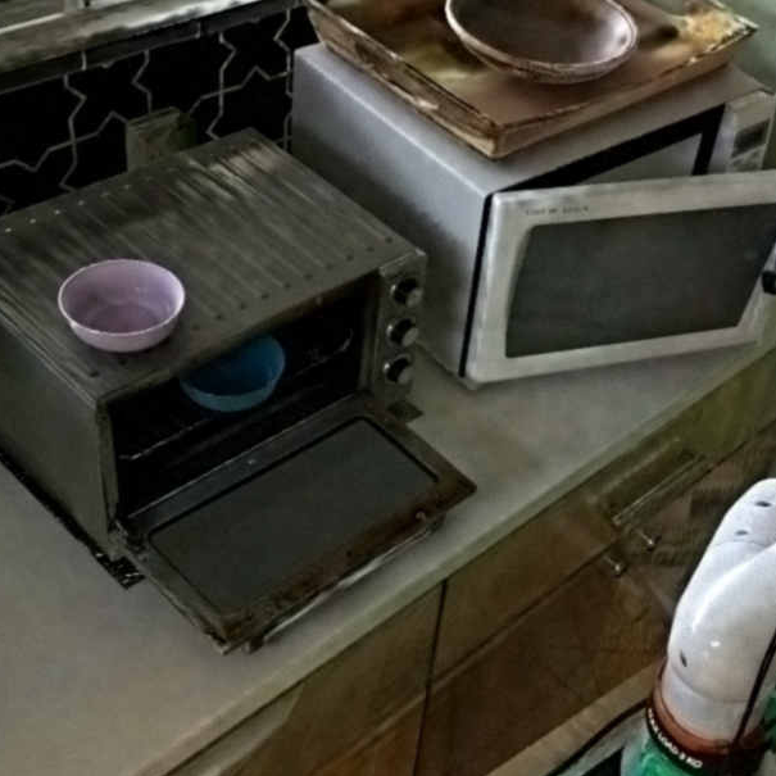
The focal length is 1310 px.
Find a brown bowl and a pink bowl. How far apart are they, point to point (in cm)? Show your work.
Brown bowl: pixel (502, 31), depth ≈ 174.1 cm
Pink bowl: pixel (125, 294), depth ≈ 132.4 cm
Difference across the image ≈ 52.0 cm
Depth difference = 174.1 - 132.4 = 41.7 cm
Distance = √(difference across the image² + depth difference²) = √(52.0² + 41.7²) = 66.7 cm
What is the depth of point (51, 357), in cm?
125.3
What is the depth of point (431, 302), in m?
1.653
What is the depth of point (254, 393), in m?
1.358
